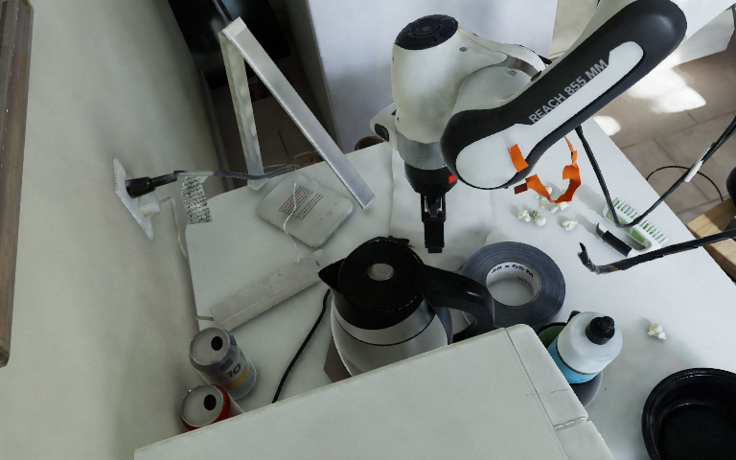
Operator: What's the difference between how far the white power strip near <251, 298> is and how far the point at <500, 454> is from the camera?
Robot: approx. 45.2 cm
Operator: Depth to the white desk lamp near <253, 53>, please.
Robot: approx. 78.2 cm
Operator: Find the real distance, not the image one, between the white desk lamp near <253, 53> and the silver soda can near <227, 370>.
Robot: approx. 42.8 cm
